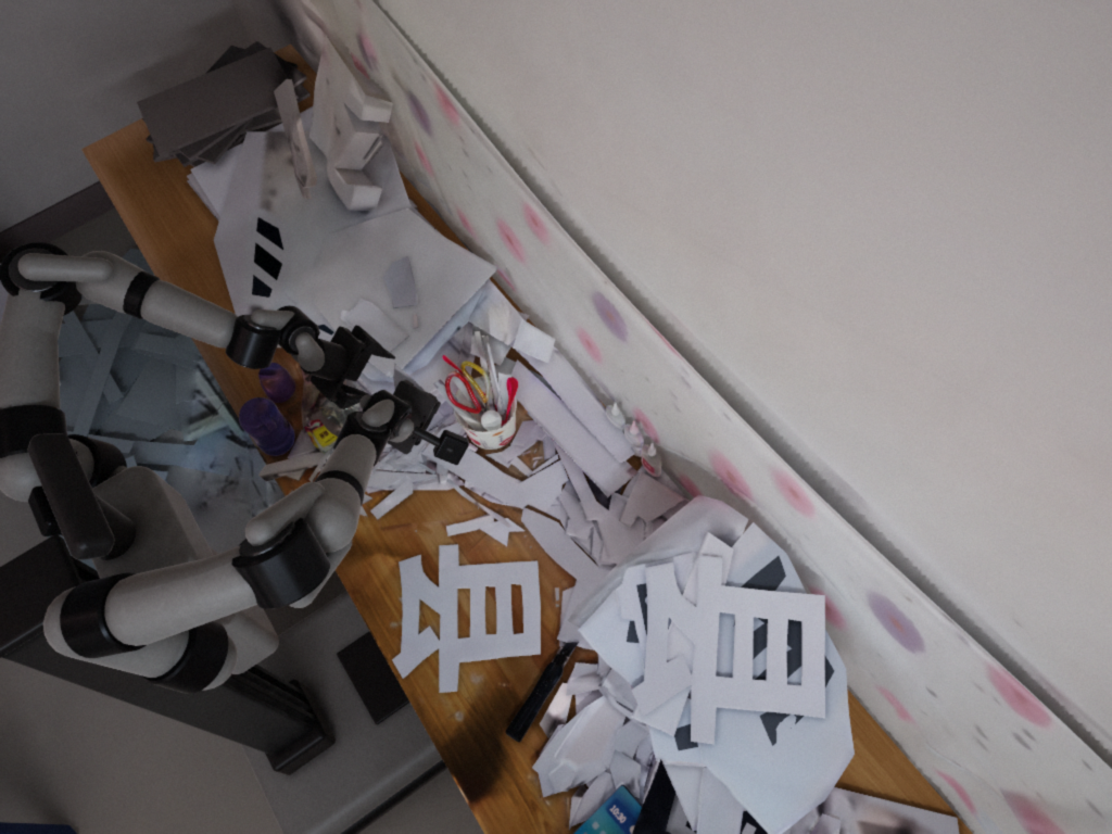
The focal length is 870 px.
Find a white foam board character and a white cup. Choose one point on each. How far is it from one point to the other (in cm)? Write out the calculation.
White foam board character: at (481, 644), depth ≈ 150.7 cm
White cup: at (502, 437), depth ≈ 164.6 cm
Offset in the image plane ≈ 35.8 cm
Depth offset = 164.6 - 150.7 = 13.9 cm
Straight-line distance = √(offset in the image plane² + depth offset²) = √(35.8² + 13.9²) = 38.4 cm
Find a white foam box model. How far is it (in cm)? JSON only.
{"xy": [346, 128], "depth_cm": 187.4}
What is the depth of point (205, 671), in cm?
109.2
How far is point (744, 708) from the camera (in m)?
1.184
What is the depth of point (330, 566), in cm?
98.8
